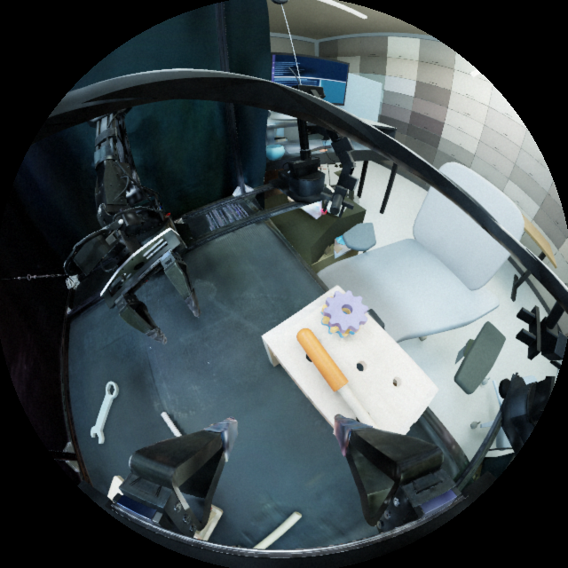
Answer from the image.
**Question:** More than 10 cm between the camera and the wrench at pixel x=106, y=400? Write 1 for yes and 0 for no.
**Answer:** 1

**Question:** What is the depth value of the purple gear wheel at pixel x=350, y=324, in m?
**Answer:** Around 0.207 m.

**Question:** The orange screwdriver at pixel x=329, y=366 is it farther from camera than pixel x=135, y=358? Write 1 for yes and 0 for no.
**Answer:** 0

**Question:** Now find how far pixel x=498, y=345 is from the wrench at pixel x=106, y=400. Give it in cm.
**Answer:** Just about 104.0 cm.

